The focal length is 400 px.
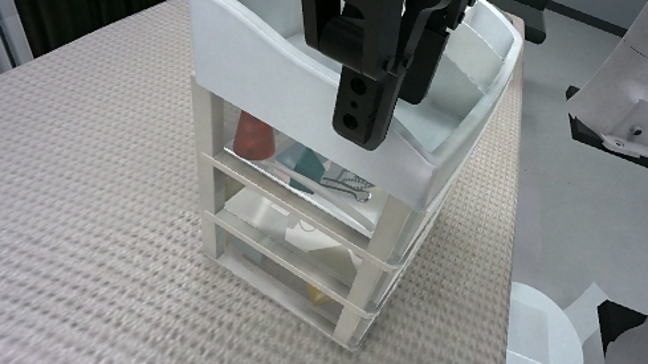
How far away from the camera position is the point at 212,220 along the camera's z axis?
1.095 feet

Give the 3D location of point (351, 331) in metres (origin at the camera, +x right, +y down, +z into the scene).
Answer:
(0.024, 0.115, 0.315)

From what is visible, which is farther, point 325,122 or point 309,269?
point 309,269

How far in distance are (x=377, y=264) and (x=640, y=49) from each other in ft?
1.923

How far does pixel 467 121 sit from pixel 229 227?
0.197 m

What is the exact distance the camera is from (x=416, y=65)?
0.590 ft

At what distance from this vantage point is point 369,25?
9.9 centimetres

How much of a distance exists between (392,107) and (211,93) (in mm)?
136

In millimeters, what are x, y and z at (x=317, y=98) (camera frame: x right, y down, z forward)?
(-2, -41, 200)

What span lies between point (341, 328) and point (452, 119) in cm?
18.4

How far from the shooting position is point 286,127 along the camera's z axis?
8.82 inches

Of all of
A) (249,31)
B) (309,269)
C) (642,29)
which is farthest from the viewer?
(642,29)

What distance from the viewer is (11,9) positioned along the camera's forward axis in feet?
2.656

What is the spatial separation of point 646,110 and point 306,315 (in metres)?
0.606

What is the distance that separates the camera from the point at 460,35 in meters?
0.285

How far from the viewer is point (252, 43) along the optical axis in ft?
0.668

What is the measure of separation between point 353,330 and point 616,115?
56.6 cm

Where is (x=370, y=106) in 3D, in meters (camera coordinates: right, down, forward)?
(0.017, -0.027, 0.141)

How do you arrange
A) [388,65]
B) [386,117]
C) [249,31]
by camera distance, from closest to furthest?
[388,65], [386,117], [249,31]

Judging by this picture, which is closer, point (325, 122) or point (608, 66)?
point (325, 122)

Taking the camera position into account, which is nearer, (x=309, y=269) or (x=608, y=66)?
(x=309, y=269)

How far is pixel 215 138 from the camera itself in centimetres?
27.5

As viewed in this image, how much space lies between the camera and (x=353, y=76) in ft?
0.453
